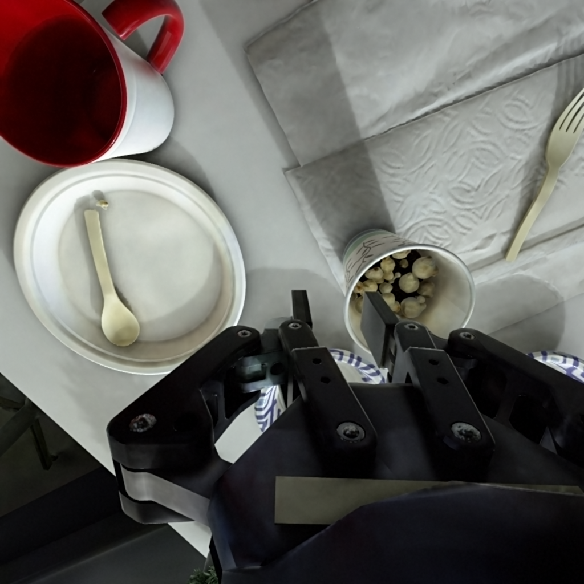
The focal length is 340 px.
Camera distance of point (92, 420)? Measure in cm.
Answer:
~42.4 centimetres
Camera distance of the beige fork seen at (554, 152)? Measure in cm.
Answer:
~29.7 centimetres
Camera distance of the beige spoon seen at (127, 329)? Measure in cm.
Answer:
~36.8 centimetres
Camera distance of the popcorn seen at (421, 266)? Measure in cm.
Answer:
~26.2 centimetres
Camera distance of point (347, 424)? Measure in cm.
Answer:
~7.5 centimetres
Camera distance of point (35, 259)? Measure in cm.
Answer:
~33.1 centimetres
